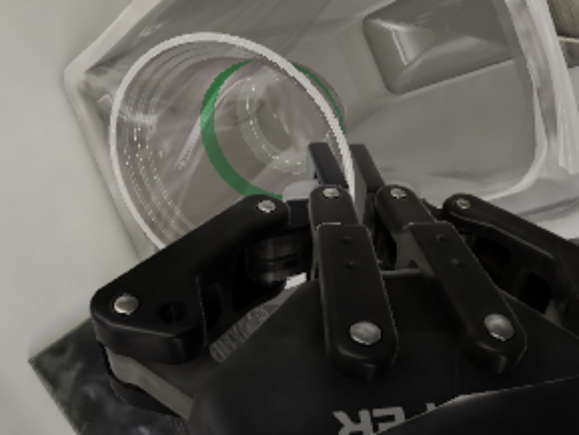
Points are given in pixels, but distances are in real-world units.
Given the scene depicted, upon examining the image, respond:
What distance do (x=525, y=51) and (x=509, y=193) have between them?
0.323ft

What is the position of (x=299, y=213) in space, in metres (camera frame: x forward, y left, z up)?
(0.128, -0.003, 0.001)

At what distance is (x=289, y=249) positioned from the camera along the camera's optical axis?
12.3cm

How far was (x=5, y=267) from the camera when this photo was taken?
0.421 metres

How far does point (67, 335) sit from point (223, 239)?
0.430m

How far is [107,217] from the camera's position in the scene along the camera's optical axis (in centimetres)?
53.2

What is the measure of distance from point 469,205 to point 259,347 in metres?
0.075

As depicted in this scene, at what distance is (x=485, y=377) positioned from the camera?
7.5cm

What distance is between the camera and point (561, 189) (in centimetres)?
27.7

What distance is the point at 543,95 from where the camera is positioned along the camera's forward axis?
261 mm

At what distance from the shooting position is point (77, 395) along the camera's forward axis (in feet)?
1.451

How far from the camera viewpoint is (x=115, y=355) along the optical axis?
0.085 metres

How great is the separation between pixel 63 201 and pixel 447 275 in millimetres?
492

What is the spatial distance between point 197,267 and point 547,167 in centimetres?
26.7

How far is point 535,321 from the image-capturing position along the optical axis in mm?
88

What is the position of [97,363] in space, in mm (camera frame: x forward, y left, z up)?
(469, 209, -164)

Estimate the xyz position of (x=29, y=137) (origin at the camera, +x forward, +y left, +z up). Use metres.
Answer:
(0.463, 0.291, 0.089)
